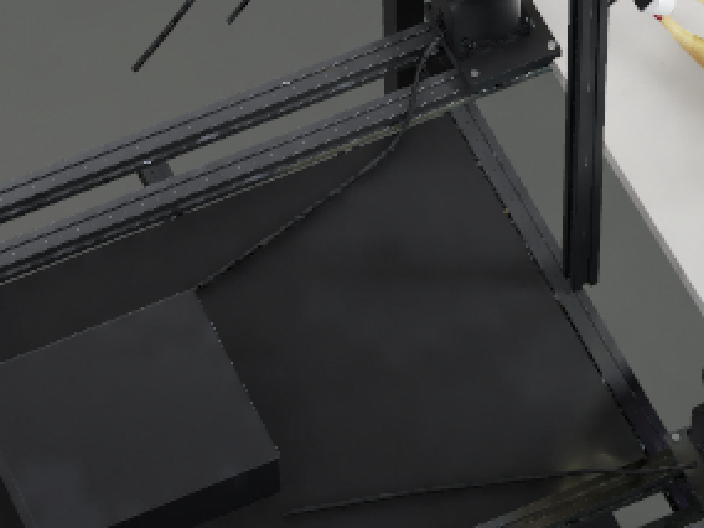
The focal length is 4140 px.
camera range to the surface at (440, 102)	4.56m.
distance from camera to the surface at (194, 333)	4.34m.
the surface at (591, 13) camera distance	4.03m.
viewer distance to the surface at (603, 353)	4.40m.
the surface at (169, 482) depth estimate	4.24m.
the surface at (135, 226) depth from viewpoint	4.49m.
